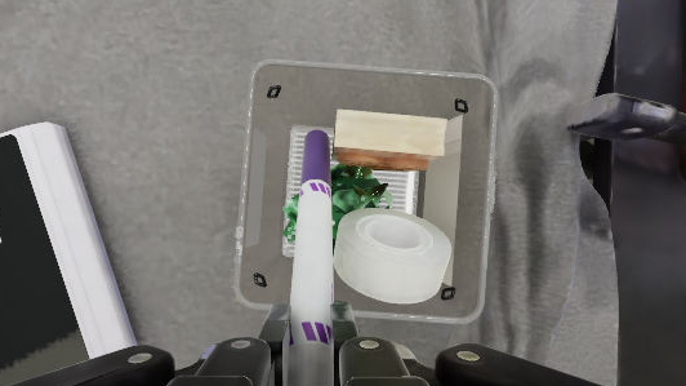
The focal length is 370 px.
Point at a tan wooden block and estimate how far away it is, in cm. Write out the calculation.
Position in the image: (388, 152)
Endpoints: (334, 137), (443, 147)
Span in the image = sqrt((443 - 334)^2 + (147 - 137)^2) = 109 px
Actual span ≈ 5.1 cm
Distance from the camera = focal length * actual span / span in the image = 370 * 5.1 / 109 = 17.3 cm
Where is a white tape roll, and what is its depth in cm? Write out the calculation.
Position in the image: (413, 262)
Endpoints: (336, 237), (444, 273)
Span in the image = sqrt((444 - 336)^2 + (273 - 237)^2) = 114 px
Actual span ≈ 4.9 cm
Distance from the camera = focal length * actual span / span in the image = 370 * 4.9 / 114 = 15.9 cm
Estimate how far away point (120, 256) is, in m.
0.22
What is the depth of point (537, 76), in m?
0.22
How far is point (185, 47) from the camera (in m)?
0.23
